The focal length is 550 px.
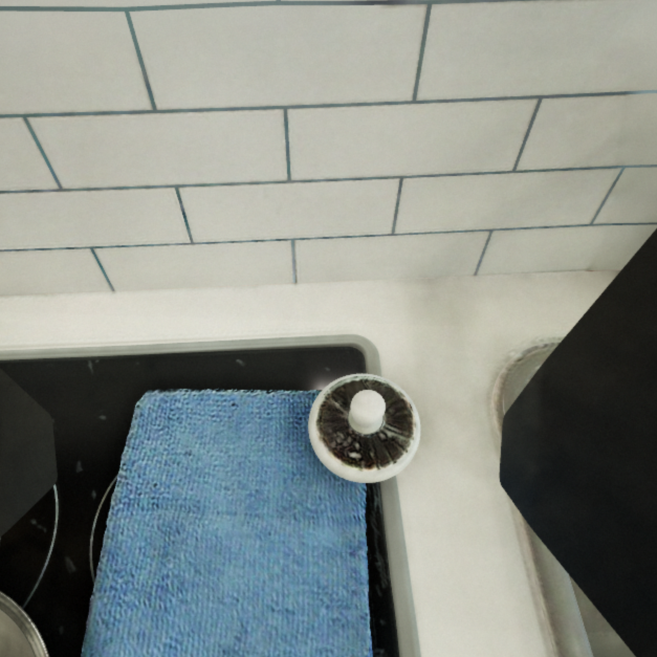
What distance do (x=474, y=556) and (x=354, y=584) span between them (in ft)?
0.174

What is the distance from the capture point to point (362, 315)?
29.0cm

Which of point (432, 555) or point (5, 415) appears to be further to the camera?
point (432, 555)

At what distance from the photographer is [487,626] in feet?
0.696

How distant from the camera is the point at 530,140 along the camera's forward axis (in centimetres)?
23.2

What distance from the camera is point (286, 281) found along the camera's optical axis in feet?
0.982

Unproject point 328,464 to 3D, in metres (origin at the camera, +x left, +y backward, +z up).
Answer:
(0.000, -0.216, -0.054)

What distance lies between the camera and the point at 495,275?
0.307m

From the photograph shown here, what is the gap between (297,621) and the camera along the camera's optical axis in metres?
0.200

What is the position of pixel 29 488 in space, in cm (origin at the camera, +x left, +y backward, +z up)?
(4.4, -8.1, -2.4)

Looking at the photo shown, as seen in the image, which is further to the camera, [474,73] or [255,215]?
[255,215]

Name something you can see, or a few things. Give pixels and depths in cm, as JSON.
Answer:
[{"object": "blue cloth", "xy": [263, 562], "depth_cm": 21.2}]

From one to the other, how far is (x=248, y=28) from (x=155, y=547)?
19.3 cm

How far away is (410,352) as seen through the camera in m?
0.279

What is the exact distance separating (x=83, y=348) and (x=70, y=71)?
13.2cm

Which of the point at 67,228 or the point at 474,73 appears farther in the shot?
the point at 67,228

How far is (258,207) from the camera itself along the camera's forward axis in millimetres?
252

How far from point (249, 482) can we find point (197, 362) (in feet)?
0.228
